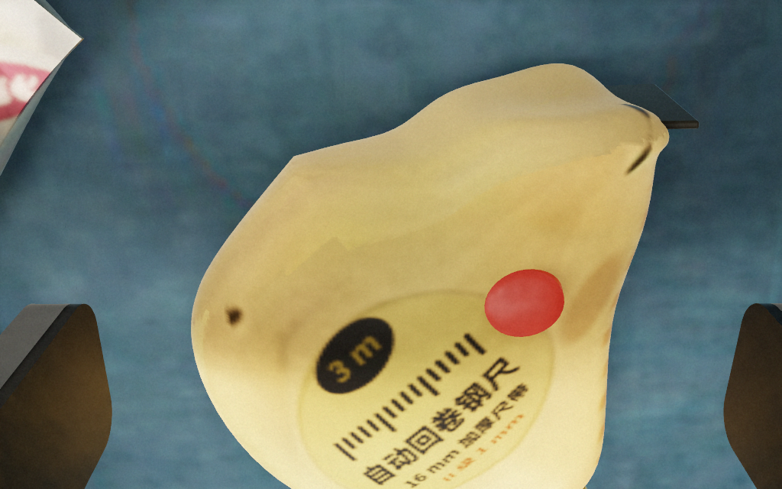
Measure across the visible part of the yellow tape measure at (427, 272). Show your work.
Actual size ≈ 5.7 cm
Edges: (243, 217), (611, 327)
Size in the image = sqrt((611 - 243)^2 + (327 - 217)^2) = 384 px
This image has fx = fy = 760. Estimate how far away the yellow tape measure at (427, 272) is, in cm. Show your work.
Depth = focal length * actual size / size in the image = 760 * 5.7 / 384 = 11.3 cm
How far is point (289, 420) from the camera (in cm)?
11.4
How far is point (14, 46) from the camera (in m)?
0.109
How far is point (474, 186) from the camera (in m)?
0.099
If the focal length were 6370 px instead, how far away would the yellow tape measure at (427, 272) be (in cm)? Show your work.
Depth = focal length * actual size / size in the image = 6370 * 5.7 / 384 = 94.6 cm
